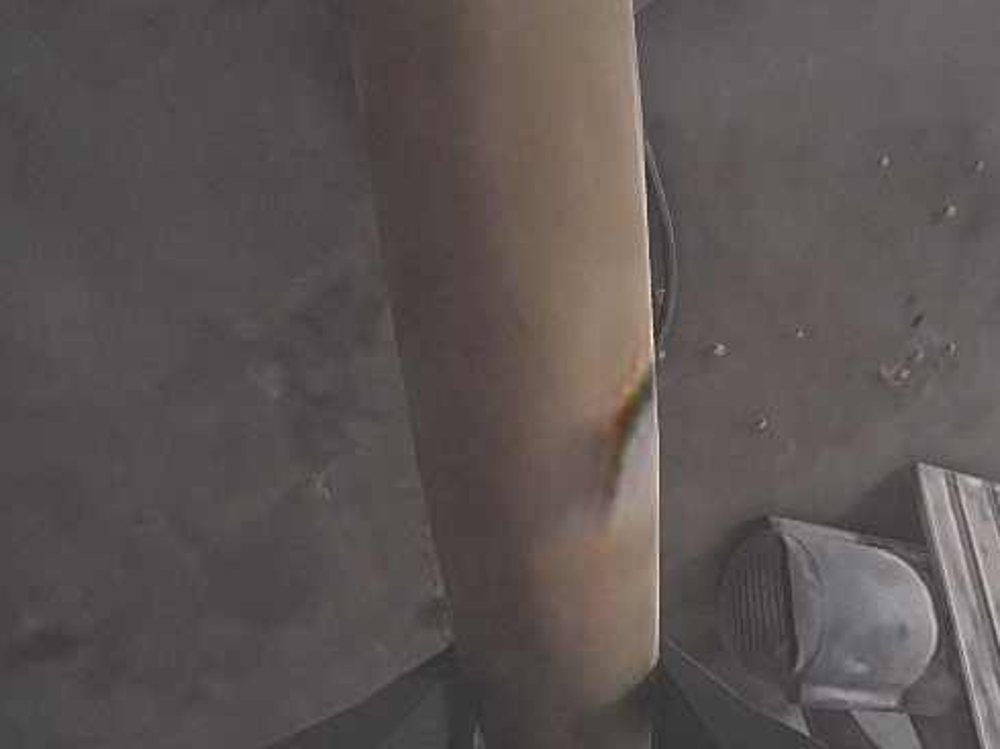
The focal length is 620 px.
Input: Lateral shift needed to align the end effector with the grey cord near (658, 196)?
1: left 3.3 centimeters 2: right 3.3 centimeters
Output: 2: right 3.3 centimeters
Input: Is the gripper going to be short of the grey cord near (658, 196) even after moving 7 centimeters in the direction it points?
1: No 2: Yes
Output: 2: Yes
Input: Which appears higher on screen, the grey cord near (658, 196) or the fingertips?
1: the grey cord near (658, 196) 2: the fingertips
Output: 1: the grey cord near (658, 196)
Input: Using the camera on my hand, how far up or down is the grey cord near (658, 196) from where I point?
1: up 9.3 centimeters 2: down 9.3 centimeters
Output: 1: up 9.3 centimeters
